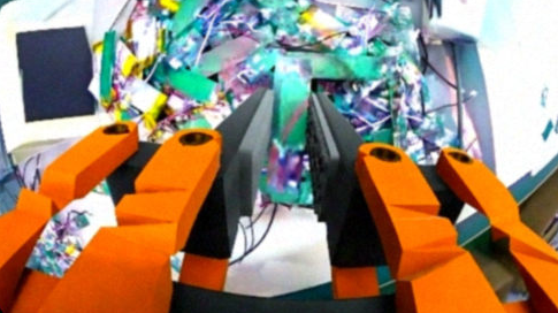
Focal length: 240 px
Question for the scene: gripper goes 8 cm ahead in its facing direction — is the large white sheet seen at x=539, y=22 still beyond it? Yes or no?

Yes

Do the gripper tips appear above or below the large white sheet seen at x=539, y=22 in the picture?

In the picture, the gripper tips are below the large white sheet seen at x=539, y=22.

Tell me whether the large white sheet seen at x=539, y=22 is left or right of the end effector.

The answer is right.

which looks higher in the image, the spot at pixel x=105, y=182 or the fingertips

The fingertips are higher in the image.

